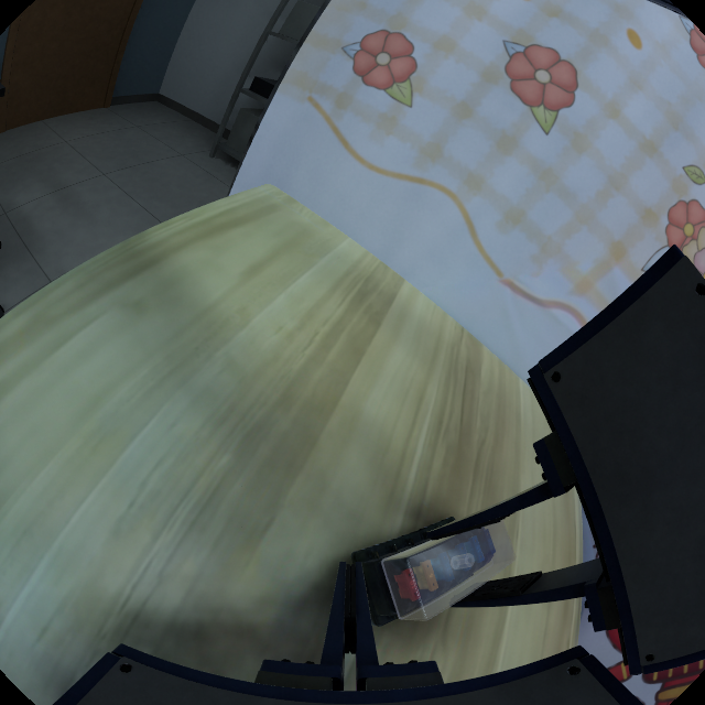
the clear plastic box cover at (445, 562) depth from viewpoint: 14.7 cm
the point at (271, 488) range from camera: 17.7 cm
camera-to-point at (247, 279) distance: 26.6 cm
